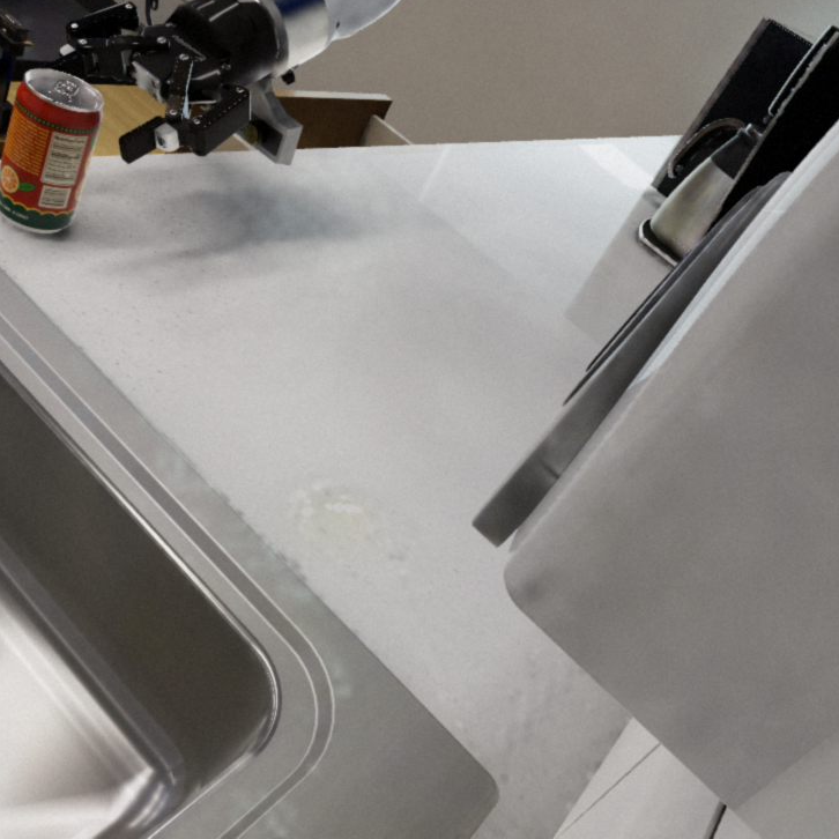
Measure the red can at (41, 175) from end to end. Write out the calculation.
True size ≈ 11.6 cm
Edges: (28, 231), (67, 74)
Apparent size = sqrt((67 - 28)^2 + (231 - 74)^2) = 162 px
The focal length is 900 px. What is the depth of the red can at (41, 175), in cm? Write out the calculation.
Distance from the camera = focal length * true size / apparent size = 900 * 11.6 / 162 = 64.4 cm
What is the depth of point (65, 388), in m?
0.550
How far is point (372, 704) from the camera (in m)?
0.472
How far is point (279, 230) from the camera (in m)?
0.841
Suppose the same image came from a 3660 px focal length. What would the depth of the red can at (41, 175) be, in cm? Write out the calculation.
Distance from the camera = focal length * true size / apparent size = 3660 * 11.6 / 162 = 262.1 cm
